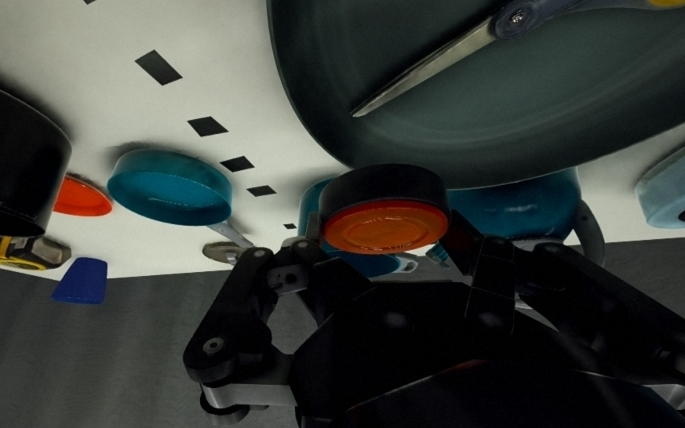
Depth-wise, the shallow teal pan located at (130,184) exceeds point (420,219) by 13.7 centimeters.
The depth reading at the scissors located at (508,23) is 14.8 centimeters.
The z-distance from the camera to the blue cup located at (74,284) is 45.7 centimeters.
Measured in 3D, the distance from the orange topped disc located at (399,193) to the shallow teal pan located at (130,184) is 29.2 centimeters.
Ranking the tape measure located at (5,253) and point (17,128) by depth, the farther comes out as the tape measure located at (5,253).
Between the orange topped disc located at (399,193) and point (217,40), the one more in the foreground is the orange topped disc located at (399,193).
